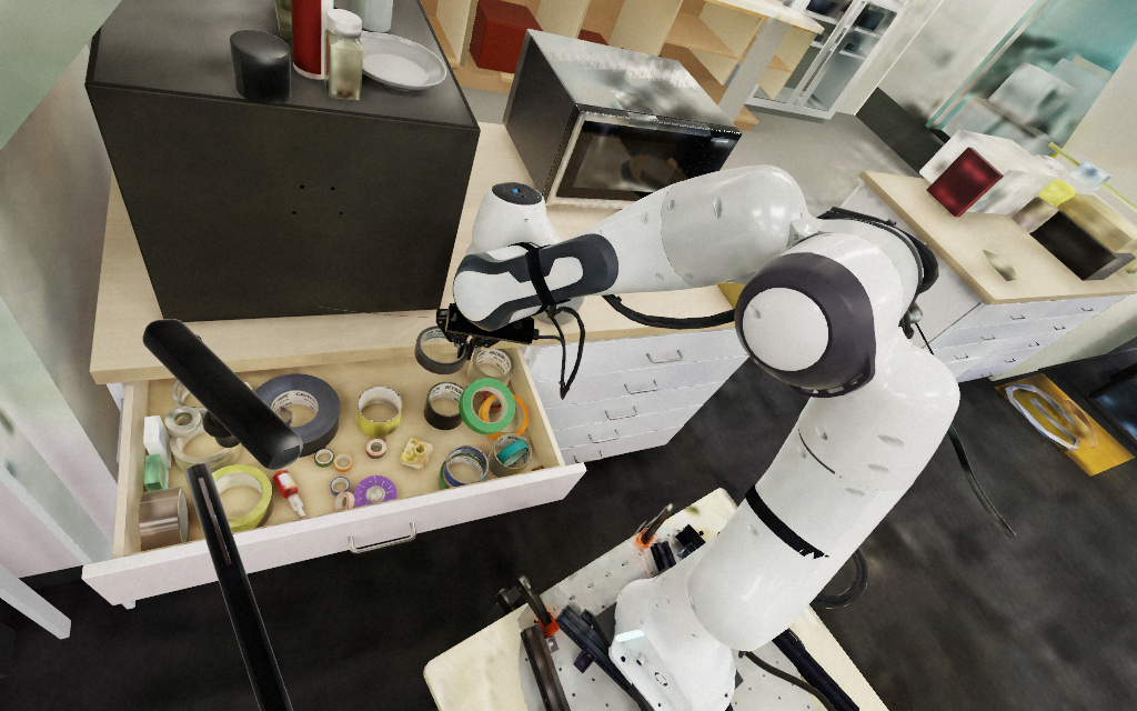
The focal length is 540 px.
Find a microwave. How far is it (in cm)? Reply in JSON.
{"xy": [604, 103], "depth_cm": 129.3}
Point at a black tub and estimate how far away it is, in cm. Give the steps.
Location: (254, 71)
Edges: (260, 31), (260, 103)
Size in pixels = 103 − 31 = 72 px
Actual size ≈ 8.3 cm
Distance = focal length × actual size / size in pixels = 540 × 8.3 / 72 = 62.2 cm
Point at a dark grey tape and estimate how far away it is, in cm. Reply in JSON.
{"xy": [423, 338], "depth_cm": 95.7}
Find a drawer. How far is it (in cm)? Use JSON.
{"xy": [591, 392], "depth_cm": 148.3}
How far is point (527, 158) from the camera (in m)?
1.480
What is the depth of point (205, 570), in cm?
81.3
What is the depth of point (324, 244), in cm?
87.4
